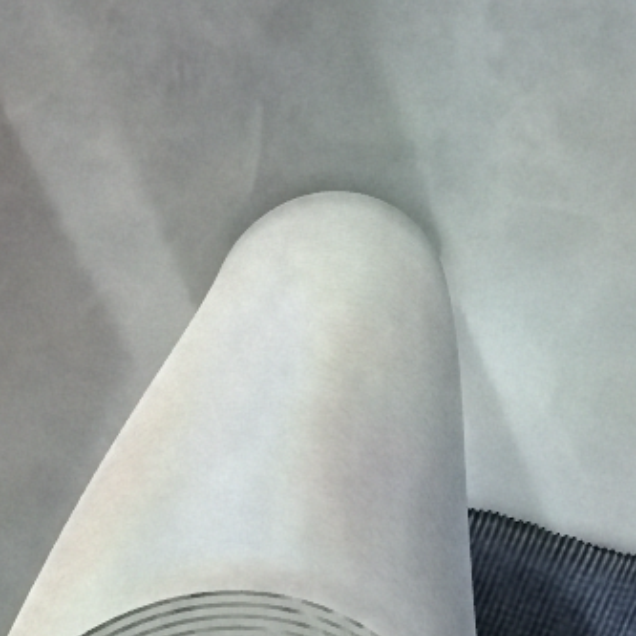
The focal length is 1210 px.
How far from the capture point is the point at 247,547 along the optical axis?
0.150 m

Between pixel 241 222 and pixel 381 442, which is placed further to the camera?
pixel 241 222

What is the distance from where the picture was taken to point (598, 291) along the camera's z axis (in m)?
0.403

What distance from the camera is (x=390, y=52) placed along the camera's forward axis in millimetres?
384

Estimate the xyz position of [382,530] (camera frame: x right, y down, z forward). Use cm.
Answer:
(0.9, 3.1, 17.3)

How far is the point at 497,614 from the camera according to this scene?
1.414 ft

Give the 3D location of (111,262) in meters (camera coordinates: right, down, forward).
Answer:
(-0.068, -0.018, 0.403)

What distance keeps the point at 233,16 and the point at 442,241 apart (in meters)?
0.096

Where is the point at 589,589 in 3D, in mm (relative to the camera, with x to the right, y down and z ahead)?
(98, 97, 425)

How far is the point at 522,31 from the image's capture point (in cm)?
38.2

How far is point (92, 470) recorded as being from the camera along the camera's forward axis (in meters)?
0.422

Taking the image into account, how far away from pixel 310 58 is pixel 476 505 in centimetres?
16.2

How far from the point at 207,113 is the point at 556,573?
0.658 ft

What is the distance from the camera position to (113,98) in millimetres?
389

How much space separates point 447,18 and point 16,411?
19.3cm

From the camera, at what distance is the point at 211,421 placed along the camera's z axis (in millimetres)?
195

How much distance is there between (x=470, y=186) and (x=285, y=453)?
228mm

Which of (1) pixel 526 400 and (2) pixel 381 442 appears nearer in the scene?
(2) pixel 381 442

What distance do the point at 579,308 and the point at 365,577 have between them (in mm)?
265

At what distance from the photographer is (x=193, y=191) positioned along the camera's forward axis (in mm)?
396
